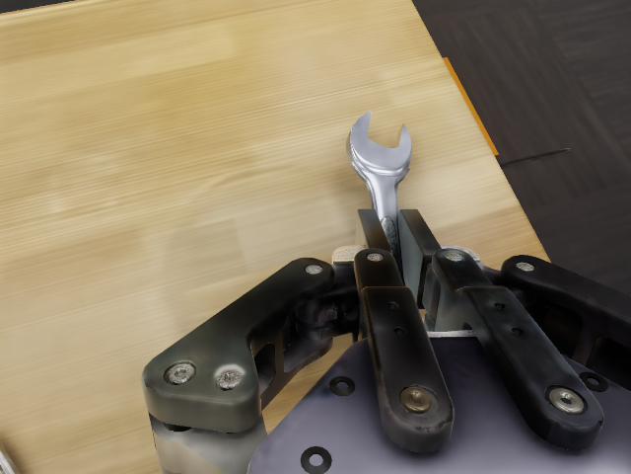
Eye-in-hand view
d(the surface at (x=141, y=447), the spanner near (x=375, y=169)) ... 0.136 metres
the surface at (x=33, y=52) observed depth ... 0.221 metres
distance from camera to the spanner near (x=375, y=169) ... 0.177 metres
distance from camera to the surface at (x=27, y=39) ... 0.224 metres
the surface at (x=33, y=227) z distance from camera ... 0.185 metres
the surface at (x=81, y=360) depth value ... 0.166 metres
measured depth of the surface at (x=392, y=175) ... 0.179 metres
